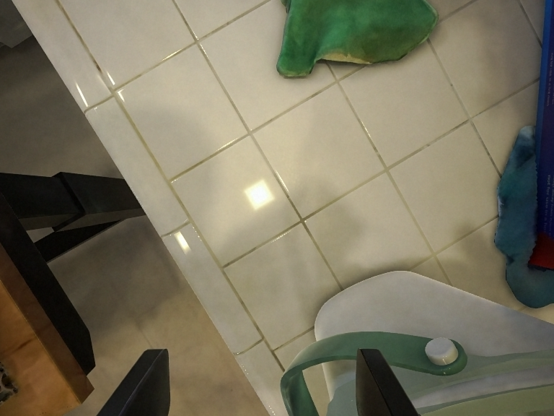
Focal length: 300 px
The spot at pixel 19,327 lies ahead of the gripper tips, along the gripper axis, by 24.8 cm.
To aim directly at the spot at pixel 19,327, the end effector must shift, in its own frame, down.
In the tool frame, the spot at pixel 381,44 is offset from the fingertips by 11.5 cm to the right, 20.6 cm up and 23.5 cm forward.
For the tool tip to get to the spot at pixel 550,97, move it 30.3 cm to the right, 15.3 cm up and 24.0 cm forward.
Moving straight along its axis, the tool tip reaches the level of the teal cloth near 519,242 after 23.4 cm.
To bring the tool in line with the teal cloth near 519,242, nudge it right.
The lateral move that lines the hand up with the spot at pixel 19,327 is 30.2 cm to the left.
